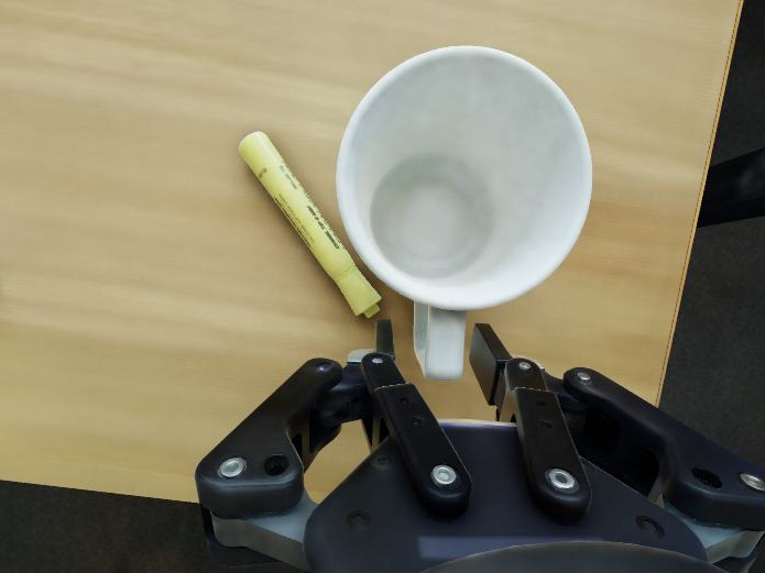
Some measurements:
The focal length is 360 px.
Q: To grasp the white cup, what opening width is needed? Reply in plain English.
A: I'd estimate 3.7 in.
Q: Any idea how far the yellow marker at <331, 256> is from the white cup at <433, 211>? Reply in plain English.
A: Around 2.6 in, point to point.
